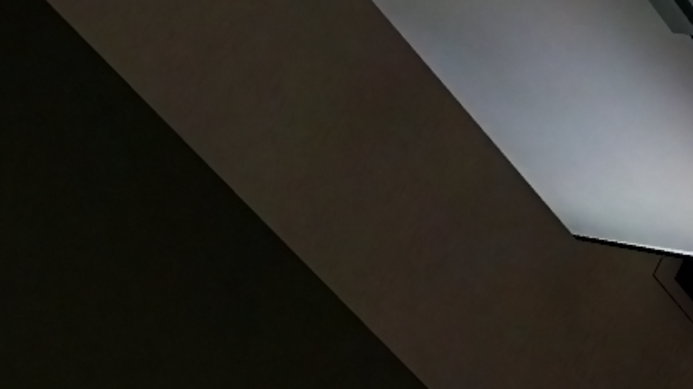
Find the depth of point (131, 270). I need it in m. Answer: 2.51 metres
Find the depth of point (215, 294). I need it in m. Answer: 2.59 metres
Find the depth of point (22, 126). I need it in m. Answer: 2.40 metres
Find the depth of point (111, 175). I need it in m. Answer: 2.48 metres
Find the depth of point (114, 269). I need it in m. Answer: 2.50 metres
